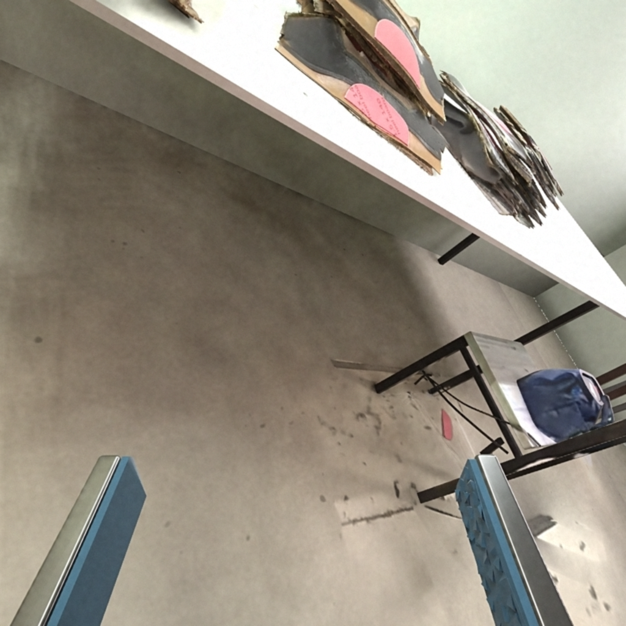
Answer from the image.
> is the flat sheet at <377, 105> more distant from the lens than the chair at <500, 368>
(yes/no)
No.
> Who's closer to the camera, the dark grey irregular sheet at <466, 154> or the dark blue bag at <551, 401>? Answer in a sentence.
Between the dark grey irregular sheet at <466, 154> and the dark blue bag at <551, 401>, the one more in the foreground is the dark grey irregular sheet.
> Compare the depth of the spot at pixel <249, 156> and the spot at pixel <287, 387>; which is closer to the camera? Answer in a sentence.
Checking the spot at pixel <249, 156> against the spot at pixel <287, 387>, the one with less depth is the spot at pixel <287, 387>.
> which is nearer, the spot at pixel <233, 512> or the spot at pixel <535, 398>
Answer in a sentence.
Between the spot at pixel <233, 512> and the spot at pixel <535, 398>, the one closer to the camera is the spot at pixel <233, 512>.
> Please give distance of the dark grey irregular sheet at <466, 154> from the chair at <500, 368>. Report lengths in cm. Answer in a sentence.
The vector from the dark grey irregular sheet at <466, 154> to the chair at <500, 368> has a length of 64.6 cm.
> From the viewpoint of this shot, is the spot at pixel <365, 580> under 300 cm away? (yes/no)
Yes.
